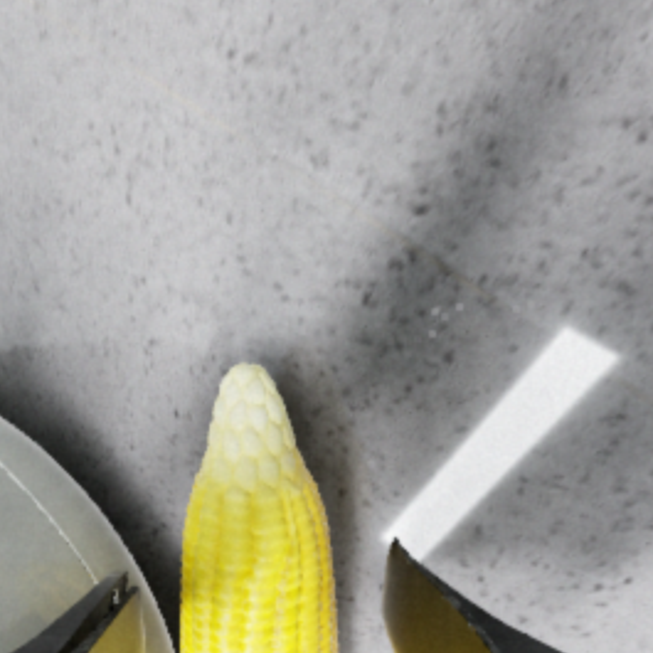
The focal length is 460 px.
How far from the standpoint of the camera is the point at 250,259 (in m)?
0.136

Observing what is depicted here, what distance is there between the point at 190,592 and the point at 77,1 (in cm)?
16.1

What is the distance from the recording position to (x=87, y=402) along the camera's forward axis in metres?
0.156

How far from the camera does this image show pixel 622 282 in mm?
114

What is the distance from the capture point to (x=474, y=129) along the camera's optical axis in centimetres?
12.1

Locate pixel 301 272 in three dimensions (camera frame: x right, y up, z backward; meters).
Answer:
(-0.011, 0.009, -0.132)

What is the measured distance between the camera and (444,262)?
123mm

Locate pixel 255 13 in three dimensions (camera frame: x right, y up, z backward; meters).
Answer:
(-0.022, 0.065, -0.132)

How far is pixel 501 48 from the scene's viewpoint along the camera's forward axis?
0.119m

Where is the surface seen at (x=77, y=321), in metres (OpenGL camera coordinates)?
(-0.090, -0.002, -0.154)

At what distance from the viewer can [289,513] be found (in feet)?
0.332

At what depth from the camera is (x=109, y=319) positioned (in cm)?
15.0

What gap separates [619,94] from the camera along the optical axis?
114 millimetres
